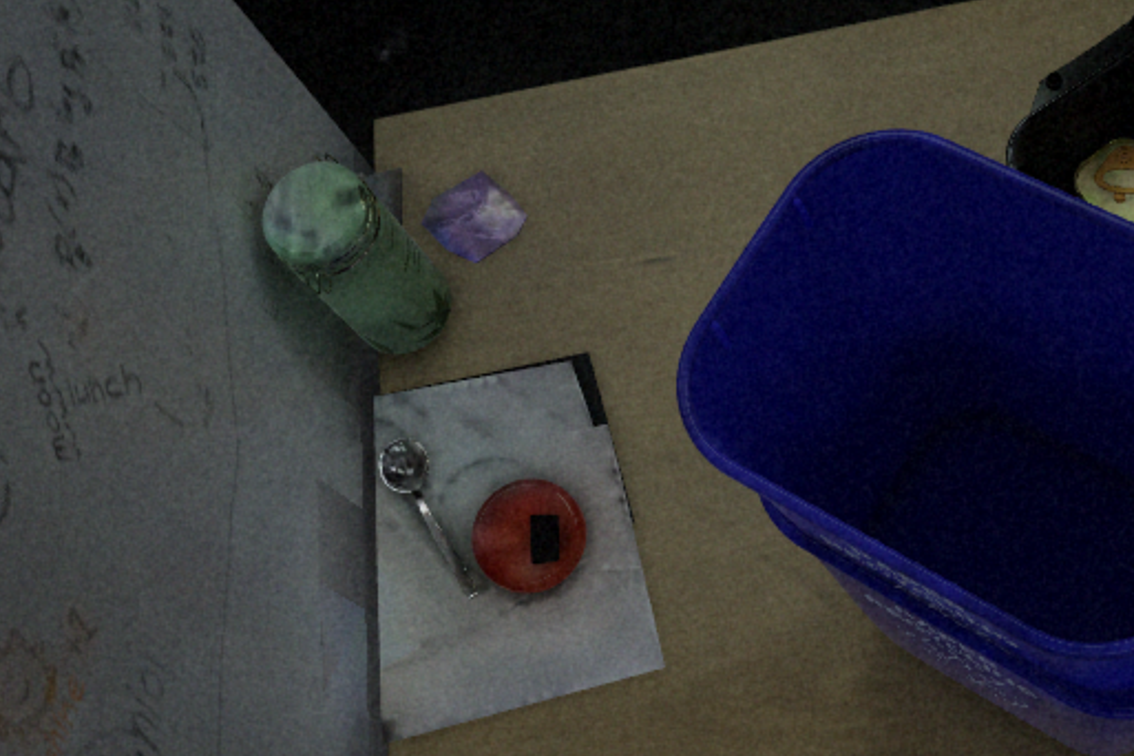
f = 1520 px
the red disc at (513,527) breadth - 0.093 metres.
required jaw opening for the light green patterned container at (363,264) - 0.084 metres.
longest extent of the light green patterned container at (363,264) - 0.180 metres.
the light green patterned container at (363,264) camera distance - 1.150 metres.
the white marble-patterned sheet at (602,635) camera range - 1.179 metres.
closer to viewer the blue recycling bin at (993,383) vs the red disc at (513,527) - The blue recycling bin.
